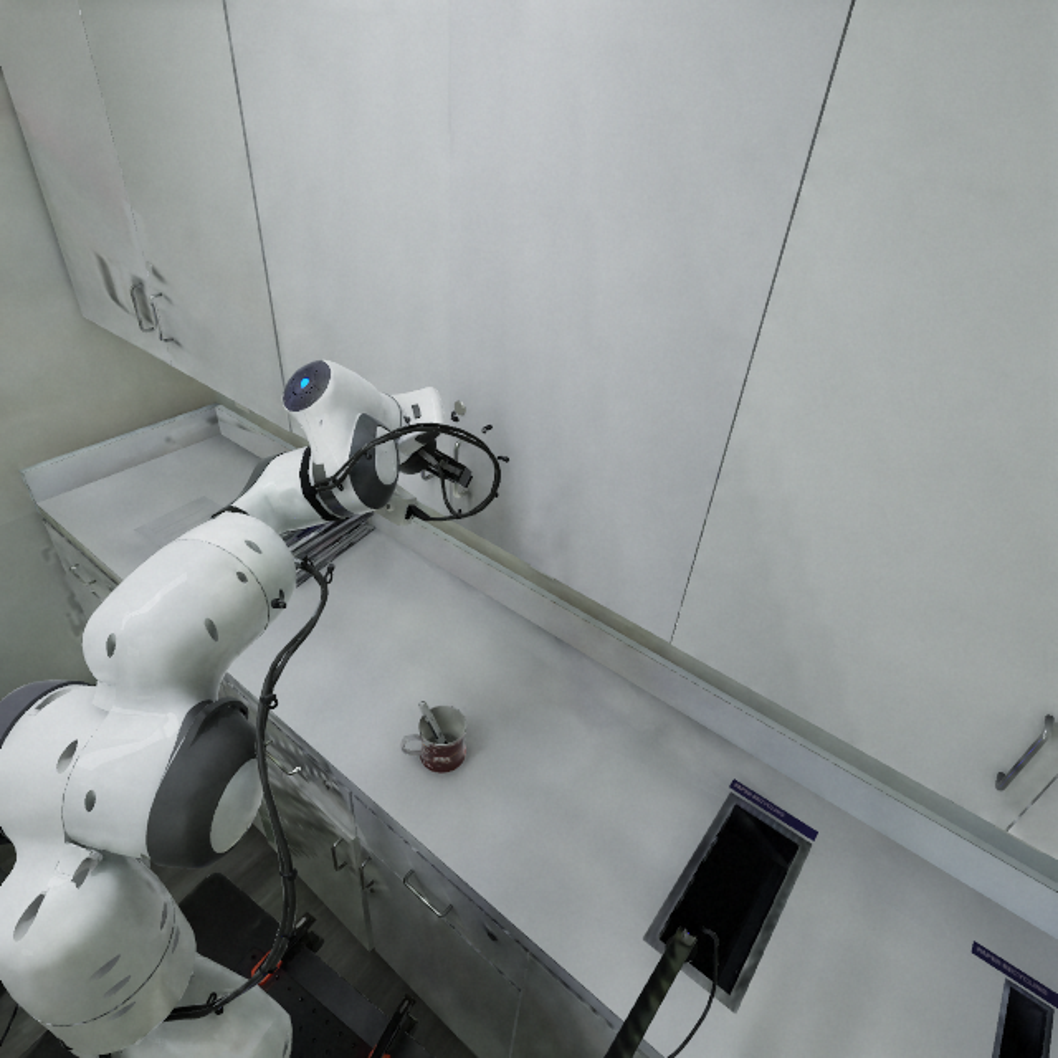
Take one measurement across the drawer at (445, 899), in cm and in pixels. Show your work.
Real size ≈ 43.7 cm
Edge pixels: (355, 819), (525, 970)
Size in the image = √((525 - 355)² + (970 - 819)²) = 227 px
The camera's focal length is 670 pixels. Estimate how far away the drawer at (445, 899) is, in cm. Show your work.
Depth = focal length × real size / size in the image = 670 × 43.7 / 227 = 129.0 cm
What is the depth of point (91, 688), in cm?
53.0
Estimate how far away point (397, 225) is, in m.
0.960
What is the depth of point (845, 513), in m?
0.734
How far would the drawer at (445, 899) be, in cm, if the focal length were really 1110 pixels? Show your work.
Depth = focal length × real size / size in the image = 1110 × 43.7 / 227 = 213.7 cm
